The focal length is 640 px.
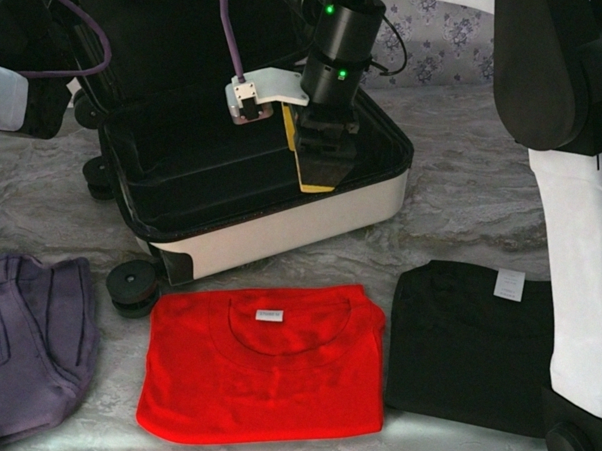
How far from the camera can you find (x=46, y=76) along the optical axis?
633mm

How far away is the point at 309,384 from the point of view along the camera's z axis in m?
0.649

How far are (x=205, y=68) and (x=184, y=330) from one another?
1.459 feet

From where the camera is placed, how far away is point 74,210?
3.033 feet

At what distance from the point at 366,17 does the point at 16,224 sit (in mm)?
601

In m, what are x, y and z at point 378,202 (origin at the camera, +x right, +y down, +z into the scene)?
(0.099, -0.029, 0.813)

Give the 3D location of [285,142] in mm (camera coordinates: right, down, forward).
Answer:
(-24, -129, 999)

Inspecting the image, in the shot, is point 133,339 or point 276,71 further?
point 133,339

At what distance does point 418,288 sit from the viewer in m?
0.740

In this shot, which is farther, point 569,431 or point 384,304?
point 384,304

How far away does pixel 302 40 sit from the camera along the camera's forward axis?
0.995 metres

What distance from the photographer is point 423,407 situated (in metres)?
0.620

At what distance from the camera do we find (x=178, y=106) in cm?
96.1

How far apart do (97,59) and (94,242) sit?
270 mm

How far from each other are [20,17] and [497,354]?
0.582 meters

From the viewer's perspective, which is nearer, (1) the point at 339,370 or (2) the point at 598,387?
(2) the point at 598,387

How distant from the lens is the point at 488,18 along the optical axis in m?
1.070
